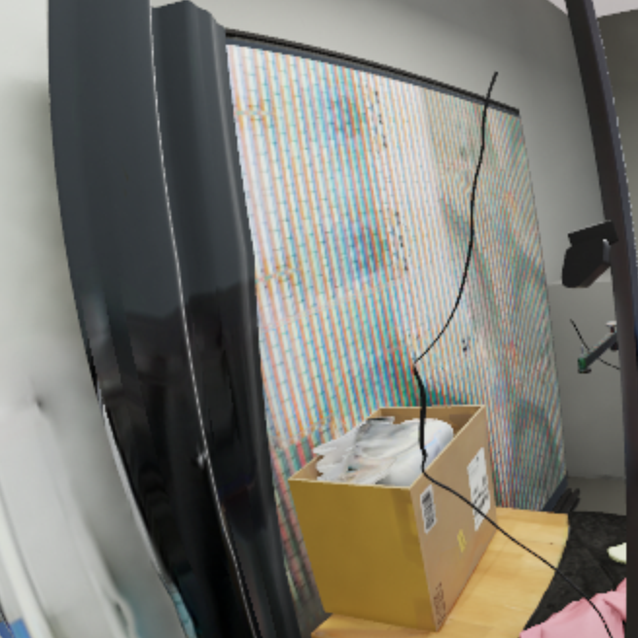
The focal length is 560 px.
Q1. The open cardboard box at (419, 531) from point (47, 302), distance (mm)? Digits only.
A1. 773

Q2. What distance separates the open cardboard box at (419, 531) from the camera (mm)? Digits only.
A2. 867

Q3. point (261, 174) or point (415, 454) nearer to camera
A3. point (415, 454)

